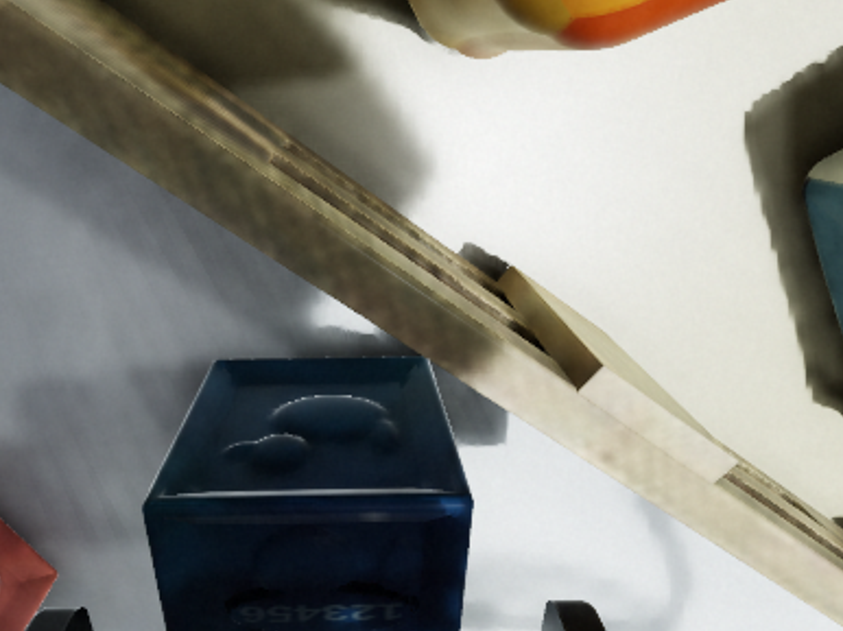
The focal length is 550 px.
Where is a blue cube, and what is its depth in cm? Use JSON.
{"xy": [265, 490], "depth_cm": 9.5}
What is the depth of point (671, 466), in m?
0.086
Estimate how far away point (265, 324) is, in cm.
13.3
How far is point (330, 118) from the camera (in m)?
0.111
